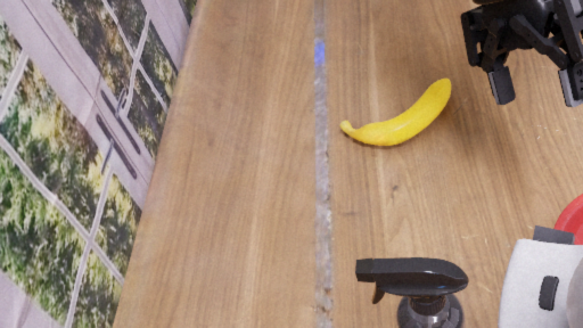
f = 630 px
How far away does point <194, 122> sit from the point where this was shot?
Approximately 1012mm
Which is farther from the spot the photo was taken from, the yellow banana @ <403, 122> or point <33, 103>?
The yellow banana @ <403, 122>
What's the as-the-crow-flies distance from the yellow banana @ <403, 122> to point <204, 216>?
Approximately 301mm
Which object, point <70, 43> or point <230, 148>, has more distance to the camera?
Point <230, 148>
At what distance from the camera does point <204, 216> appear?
Approximately 867mm
